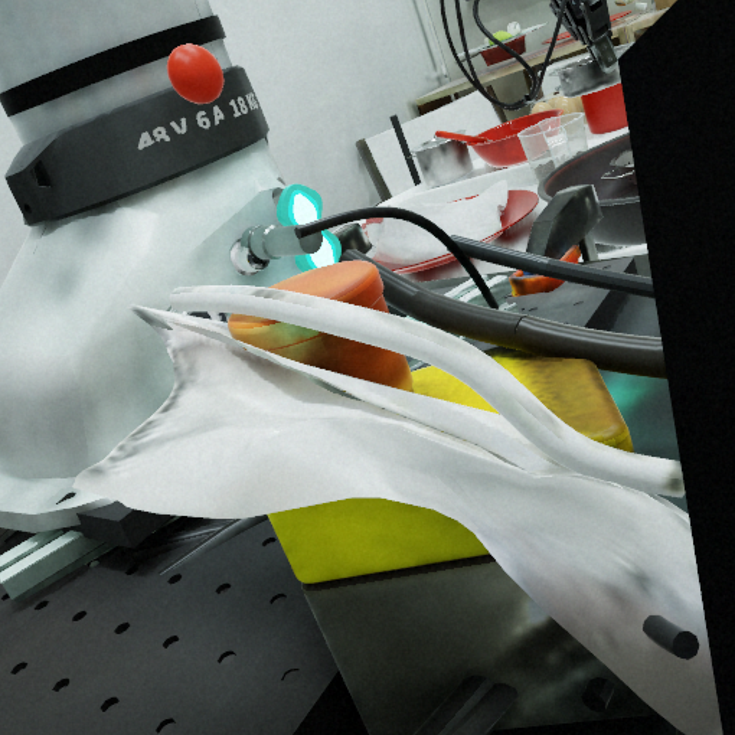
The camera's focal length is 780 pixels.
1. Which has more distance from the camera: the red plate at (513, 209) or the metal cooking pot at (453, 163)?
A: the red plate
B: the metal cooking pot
B
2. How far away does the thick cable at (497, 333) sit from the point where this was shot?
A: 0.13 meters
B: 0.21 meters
B
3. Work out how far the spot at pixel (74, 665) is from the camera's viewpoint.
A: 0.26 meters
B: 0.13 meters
A
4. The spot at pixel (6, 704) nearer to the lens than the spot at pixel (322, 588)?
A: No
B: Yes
A
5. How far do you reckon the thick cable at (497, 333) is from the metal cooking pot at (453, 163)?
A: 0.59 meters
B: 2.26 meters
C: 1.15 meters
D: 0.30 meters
C
